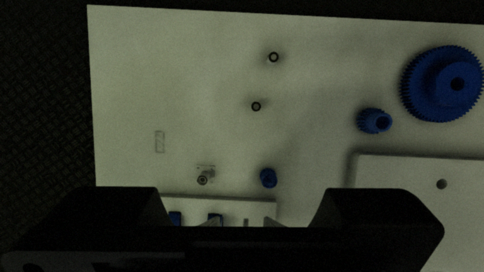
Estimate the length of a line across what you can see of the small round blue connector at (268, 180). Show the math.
Physical span ≈ 1.9 cm
Edges: (265, 168), (271, 188)
Apparent span = sqrt((271 - 265)^2 + (188 - 168)^2) = 21 px
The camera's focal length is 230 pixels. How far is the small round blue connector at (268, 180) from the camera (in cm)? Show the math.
Distance = focal length * physical span / apparent span = 230 * 1.9 / 21 = 20.8 cm
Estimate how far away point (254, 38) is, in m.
0.189
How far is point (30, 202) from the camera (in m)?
0.221
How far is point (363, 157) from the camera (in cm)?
19.1
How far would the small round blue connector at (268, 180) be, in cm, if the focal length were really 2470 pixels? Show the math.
Distance = focal length * physical span / apparent span = 2470 * 1.9 / 21 = 223.5 cm
